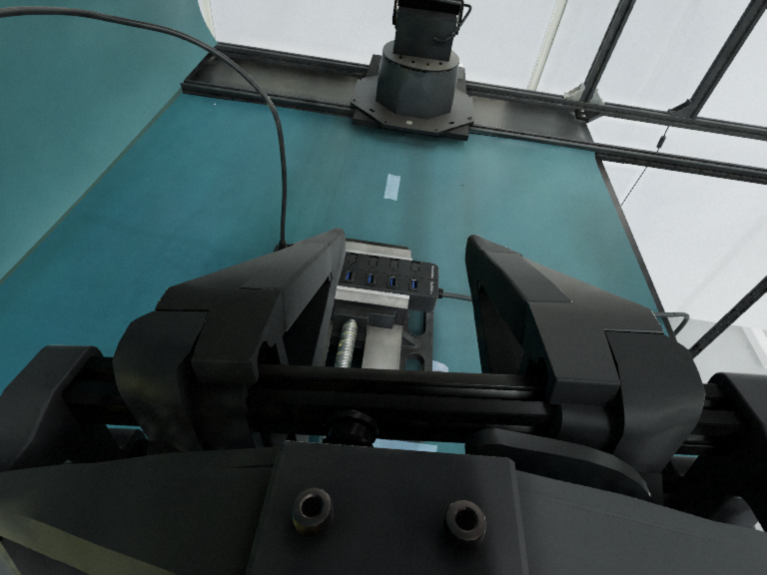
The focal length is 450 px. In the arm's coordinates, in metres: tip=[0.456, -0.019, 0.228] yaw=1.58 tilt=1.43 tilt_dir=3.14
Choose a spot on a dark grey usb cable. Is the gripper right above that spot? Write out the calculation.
Dark grey usb cable: pixel (108, 18)
Spot straight below the gripper: (359, 484)
Offset right in the picture ~ -0.179 m
Offset up in the picture ~ 0.146 m
Picture right, in the arm's axes = (cos(yaw), sin(yaw)) = (cos(1.58), sin(1.58)) = (-0.009, 1.000)
Picture up, in the arm's axes = (-sin(yaw), cos(yaw)) = (-1.000, -0.009)
Move = offset right * picture right + offset up * picture up = -0.179 * (-0.009, 1.000) + 0.146 * (-1.000, -0.009) = (-0.144, -0.180) m
New position = tip + move = (0.456, -0.019) + (-0.144, -0.180) = (0.312, -0.199) m
Distance to move = sqrt((-0.144)**2 + (-0.180)**2) = 0.231 m
Lined up (within 0.02 m)? 0.231 >= 0.02, so no
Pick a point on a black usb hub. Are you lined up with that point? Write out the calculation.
Black usb hub: pixel (358, 270)
Spot straight below the gripper: (359, 484)
Offset right in the picture ~ -0.026 m
Offset up in the picture ~ 0.178 m
Picture right, in the arm's axes = (cos(yaw), sin(yaw)) = (cos(1.58), sin(1.58)) = (-0.009, 1.000)
Picture up, in the arm's axes = (-sin(yaw), cos(yaw)) = (-1.000, -0.009)
Move = offset right * picture right + offset up * picture up = -0.026 * (-0.009, 1.000) + 0.178 * (-1.000, -0.009) = (-0.178, -0.028) m
New position = tip + move = (0.456, -0.019) + (-0.178, -0.028) = (0.278, -0.047) m
Distance to move = sqrt((-0.178)**2 + (-0.028)**2) = 0.180 m
Lined up (within 0.02 m)? 0.180 >= 0.02, so no
